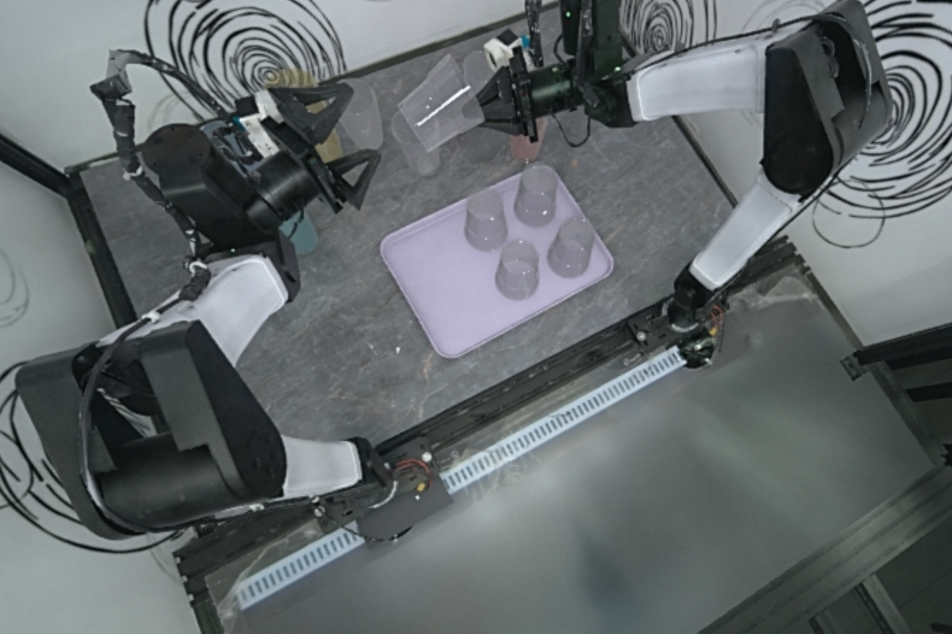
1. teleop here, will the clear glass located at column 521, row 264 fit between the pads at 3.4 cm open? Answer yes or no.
no
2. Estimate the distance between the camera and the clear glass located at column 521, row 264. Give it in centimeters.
approx. 64.8 cm
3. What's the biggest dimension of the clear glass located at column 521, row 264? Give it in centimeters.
approx. 11.2 cm
